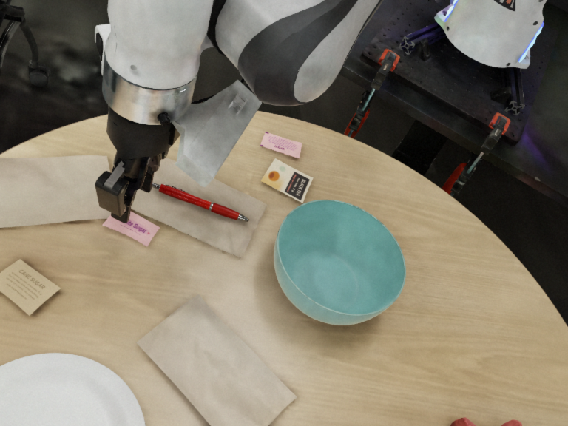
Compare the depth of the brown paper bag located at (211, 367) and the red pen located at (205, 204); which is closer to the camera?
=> brown paper bag
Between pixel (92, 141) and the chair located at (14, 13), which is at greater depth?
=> chair located at (14, 13)
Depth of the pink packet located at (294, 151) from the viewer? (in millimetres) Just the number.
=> 913
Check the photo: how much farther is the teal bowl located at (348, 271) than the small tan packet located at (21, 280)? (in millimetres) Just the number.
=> 144
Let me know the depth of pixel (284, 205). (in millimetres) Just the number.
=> 844
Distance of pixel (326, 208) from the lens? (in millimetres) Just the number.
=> 788
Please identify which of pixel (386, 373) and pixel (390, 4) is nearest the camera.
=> pixel (386, 373)
